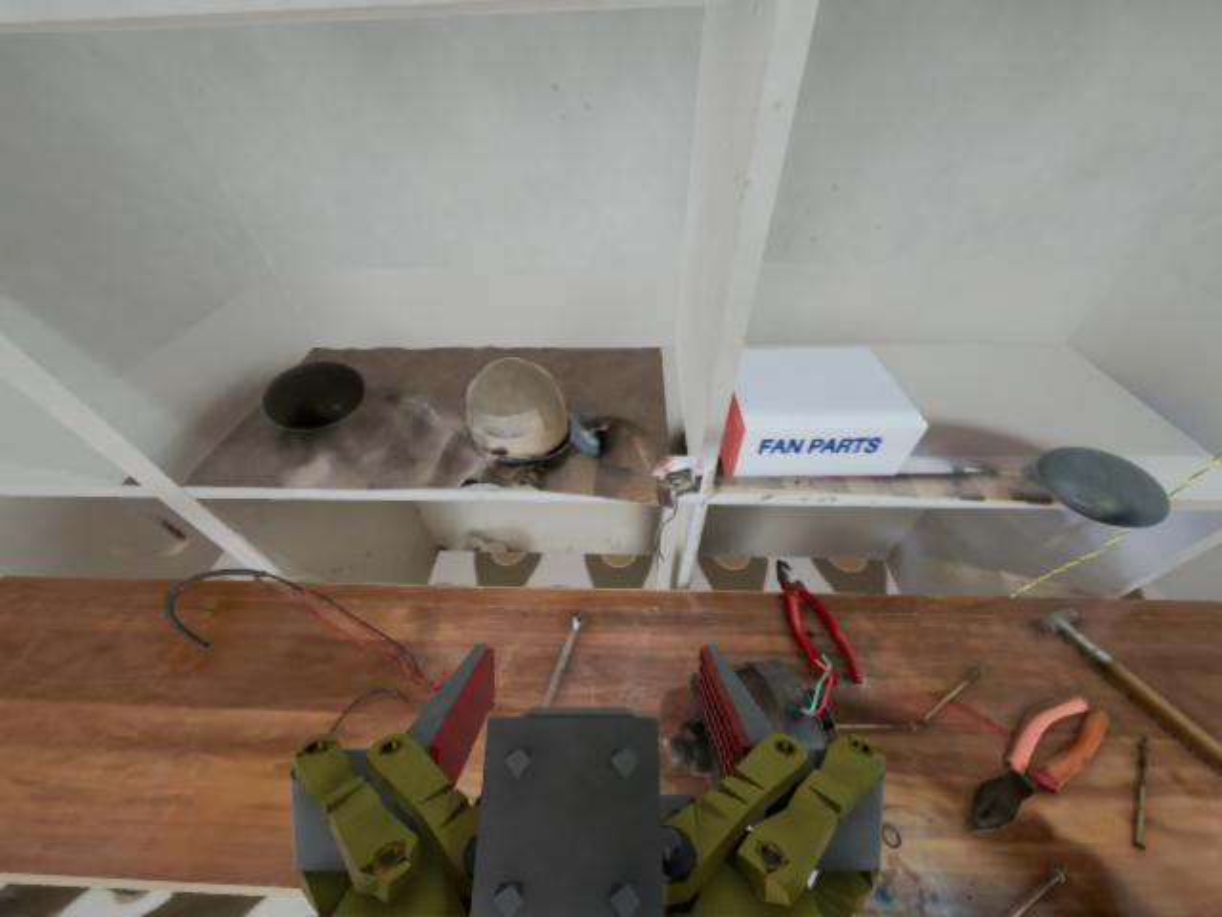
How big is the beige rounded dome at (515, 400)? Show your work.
Actual size: about 12.3 cm
Opposite edges: (508, 357), (527, 467)
Size in the image = sqrt((527 - 508)^2 + (467 - 357)^2) = 112 px
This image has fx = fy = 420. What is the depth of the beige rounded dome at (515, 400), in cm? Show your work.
Distance from the camera = focal length * actual size / size in the image = 420 * 12.3 / 112 = 46.1 cm
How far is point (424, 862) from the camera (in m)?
0.086
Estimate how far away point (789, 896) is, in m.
0.077
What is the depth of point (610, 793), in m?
0.064
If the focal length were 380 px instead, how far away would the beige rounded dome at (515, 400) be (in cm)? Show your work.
Distance from the camera = focal length * actual size / size in the image = 380 * 12.3 / 112 = 41.7 cm
